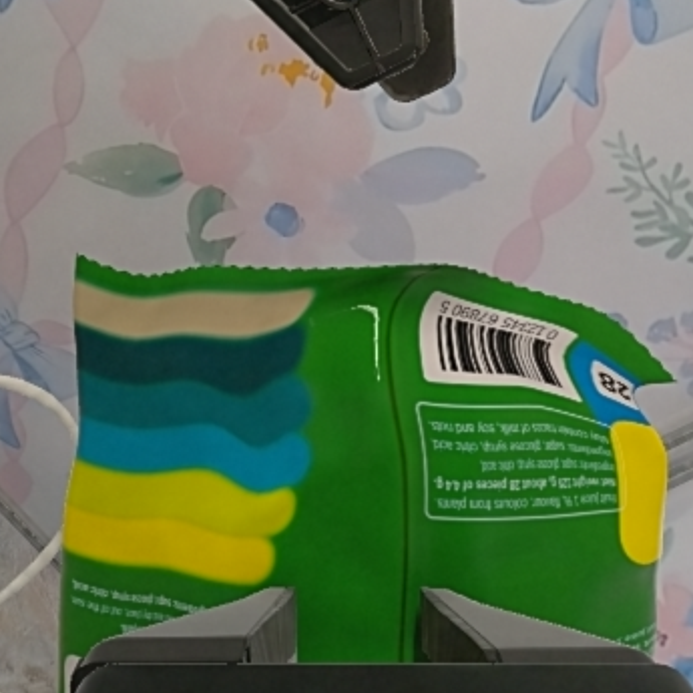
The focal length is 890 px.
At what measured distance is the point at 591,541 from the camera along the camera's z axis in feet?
0.586

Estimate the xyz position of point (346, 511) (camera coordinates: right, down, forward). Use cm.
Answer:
(0.0, 2.8, 16.9)

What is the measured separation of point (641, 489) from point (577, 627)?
0.094ft

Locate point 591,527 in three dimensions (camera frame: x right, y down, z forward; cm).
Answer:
(4.6, 3.3, 17.9)

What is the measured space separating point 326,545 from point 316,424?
0.071 ft

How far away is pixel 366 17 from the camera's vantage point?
143mm

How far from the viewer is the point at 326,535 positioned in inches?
6.70

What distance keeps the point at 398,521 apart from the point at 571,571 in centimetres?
3.7

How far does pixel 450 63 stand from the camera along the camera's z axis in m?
0.205

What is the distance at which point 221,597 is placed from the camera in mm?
174

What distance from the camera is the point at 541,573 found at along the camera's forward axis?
0.177 metres

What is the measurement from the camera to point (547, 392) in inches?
6.96

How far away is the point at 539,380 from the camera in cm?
17.7

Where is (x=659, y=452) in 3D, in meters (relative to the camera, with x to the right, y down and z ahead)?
(0.063, 0.020, 0.186)

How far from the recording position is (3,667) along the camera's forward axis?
27.96 inches

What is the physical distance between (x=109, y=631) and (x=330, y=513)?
52mm
